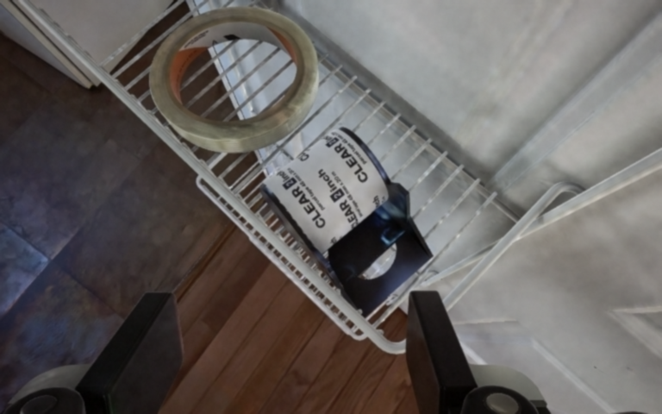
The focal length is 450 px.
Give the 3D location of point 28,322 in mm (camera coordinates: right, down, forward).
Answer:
(-672, 255, 1007)

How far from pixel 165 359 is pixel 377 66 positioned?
22.6cm

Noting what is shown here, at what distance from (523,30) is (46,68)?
131.8 cm

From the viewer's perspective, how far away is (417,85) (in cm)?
26.6

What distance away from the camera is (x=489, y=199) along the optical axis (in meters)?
0.278

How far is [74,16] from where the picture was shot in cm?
99.7

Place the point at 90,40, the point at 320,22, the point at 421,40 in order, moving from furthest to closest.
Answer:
the point at 90,40
the point at 320,22
the point at 421,40

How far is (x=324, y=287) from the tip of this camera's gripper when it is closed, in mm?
79

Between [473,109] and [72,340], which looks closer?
[473,109]

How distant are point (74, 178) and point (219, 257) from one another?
16.14 inches

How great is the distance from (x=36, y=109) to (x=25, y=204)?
0.816ft

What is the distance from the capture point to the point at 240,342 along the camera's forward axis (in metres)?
0.996

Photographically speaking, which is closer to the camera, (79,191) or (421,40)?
(421,40)

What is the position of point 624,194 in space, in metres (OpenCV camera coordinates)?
(0.130, -0.006, 0.201)

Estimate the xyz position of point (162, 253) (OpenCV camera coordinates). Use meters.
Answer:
(-0.390, 0.107, 1.051)

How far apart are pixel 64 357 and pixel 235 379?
379mm

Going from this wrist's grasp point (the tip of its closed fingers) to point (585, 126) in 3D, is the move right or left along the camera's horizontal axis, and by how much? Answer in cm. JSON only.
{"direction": "right", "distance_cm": 11.5}

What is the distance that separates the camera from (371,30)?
0.258 meters

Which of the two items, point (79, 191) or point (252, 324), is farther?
point (79, 191)

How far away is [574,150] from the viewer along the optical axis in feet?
0.668

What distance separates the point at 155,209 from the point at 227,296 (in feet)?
0.897

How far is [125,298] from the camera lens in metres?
1.022

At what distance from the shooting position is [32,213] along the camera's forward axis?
1073 millimetres

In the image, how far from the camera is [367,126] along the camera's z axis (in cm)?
35.8

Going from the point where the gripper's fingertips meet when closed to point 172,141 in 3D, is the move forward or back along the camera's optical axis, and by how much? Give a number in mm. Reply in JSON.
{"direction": "forward", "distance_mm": 99}

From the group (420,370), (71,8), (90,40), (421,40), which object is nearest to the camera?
(420,370)

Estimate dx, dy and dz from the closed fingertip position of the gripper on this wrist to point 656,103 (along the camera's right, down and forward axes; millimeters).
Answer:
(121, -65, 32)
